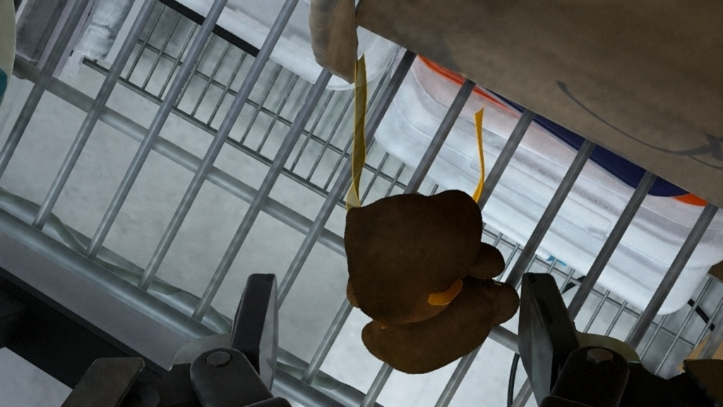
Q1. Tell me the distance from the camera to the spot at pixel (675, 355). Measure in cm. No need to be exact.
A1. Approximately 96 centimeters.

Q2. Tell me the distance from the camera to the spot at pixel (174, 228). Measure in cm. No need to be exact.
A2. Approximately 26 centimeters.

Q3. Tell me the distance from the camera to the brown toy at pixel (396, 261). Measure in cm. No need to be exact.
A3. Approximately 21 centimeters.

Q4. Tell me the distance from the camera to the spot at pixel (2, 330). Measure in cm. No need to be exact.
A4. Approximately 89 centimeters.

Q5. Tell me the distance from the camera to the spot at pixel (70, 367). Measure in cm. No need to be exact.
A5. Approximately 93 centimeters.

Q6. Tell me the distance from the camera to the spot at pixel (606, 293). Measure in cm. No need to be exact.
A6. Approximately 82 centimeters.

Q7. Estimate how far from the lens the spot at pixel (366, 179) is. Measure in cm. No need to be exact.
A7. Approximately 99 centimeters.

